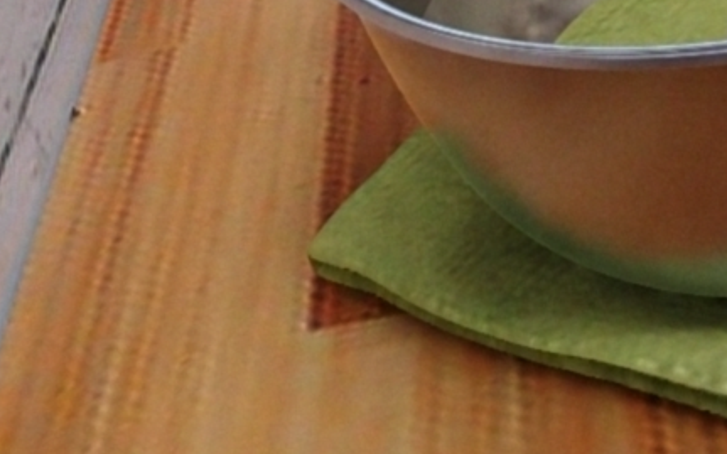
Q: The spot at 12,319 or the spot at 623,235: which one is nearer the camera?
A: the spot at 623,235
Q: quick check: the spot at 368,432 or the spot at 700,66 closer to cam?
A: the spot at 700,66
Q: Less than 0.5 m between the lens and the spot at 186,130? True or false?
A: true
